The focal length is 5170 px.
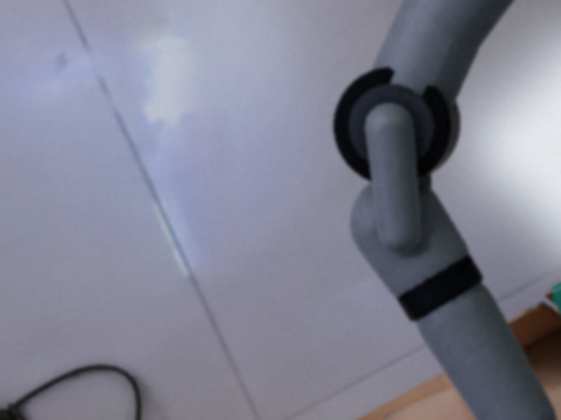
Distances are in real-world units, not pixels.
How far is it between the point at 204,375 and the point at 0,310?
0.205 m

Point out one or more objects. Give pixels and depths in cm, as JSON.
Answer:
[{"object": "black cable", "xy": [11, 417], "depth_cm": 457.8}]

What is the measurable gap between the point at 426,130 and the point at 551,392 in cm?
38.6

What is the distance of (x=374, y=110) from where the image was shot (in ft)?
12.486

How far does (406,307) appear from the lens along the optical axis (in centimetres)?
384.3

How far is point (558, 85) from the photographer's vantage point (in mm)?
4499

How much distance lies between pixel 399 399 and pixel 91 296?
0.505m

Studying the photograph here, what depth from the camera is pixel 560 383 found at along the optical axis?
162.35 inches

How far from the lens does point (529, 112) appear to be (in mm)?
4501

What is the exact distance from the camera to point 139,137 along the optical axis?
4.610 meters

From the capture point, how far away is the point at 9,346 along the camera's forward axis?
460.4 cm

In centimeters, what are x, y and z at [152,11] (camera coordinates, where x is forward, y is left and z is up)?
(463.4, 11.5, 17.8)

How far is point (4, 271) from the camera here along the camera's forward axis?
4.622 meters

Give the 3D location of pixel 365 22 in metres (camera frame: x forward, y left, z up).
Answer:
(4.568, -0.075, 0.166)
